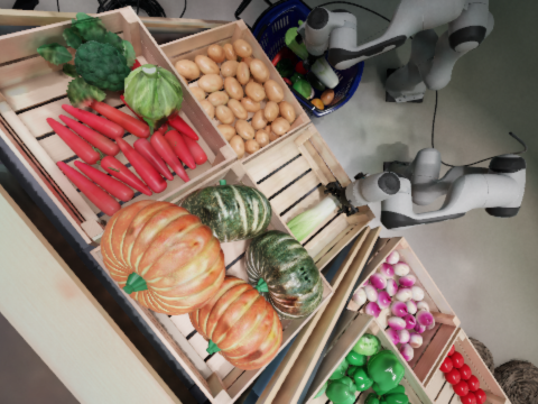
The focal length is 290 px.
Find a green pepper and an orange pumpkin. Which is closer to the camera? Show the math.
Green pepper: pixel (382, 366), depth ≈ 75.9 cm
Orange pumpkin: pixel (146, 258), depth ≈ 44.6 cm
Comparison: 44.6 < 75.9
Closer: orange pumpkin
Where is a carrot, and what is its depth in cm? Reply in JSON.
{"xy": [127, 120], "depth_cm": 71.3}
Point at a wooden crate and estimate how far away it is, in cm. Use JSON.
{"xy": [437, 348], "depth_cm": 112.2}
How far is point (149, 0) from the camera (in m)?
1.41
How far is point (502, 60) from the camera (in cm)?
160.9
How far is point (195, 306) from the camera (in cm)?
50.7
